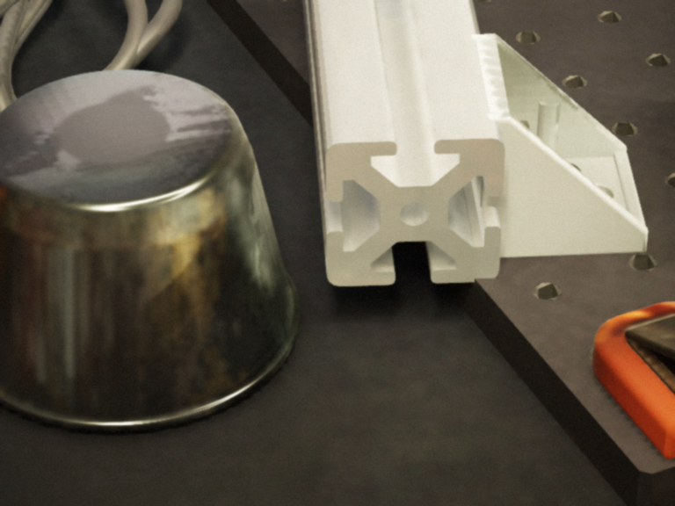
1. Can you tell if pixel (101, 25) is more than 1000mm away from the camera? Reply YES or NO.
NO.
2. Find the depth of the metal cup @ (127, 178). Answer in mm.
450mm.
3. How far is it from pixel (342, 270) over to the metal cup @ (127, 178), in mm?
61mm.
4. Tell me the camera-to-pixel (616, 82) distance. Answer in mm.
555mm.
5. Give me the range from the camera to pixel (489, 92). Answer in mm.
480mm.
